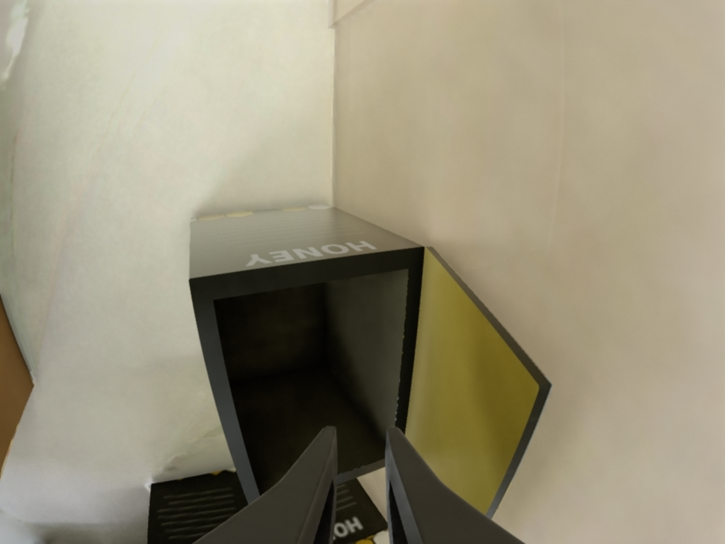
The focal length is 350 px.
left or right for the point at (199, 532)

Left, that's it.

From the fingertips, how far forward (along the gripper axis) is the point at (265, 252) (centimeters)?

That'd be 6.6 cm.

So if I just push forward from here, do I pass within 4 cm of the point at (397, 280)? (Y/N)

Y

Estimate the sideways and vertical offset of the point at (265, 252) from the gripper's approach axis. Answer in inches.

It's 1.6 in to the left and 1.5 in up.

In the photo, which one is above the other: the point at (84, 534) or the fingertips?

In the photo, the fingertips are above the point at (84, 534).

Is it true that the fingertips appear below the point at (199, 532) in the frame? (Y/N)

N.

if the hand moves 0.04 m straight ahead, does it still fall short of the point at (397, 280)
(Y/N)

Y

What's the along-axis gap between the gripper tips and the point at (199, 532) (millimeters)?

Around 72 mm forward.

